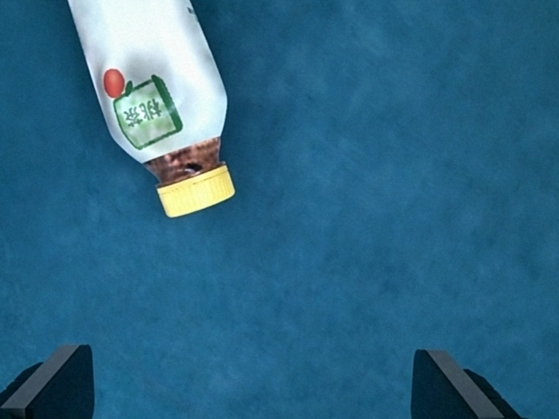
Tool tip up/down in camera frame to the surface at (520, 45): up
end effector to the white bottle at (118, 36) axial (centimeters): 12.9
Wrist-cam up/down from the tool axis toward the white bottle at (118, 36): up
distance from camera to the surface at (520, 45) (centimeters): 31.8
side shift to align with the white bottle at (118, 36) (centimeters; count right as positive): -6.7
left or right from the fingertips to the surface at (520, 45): right
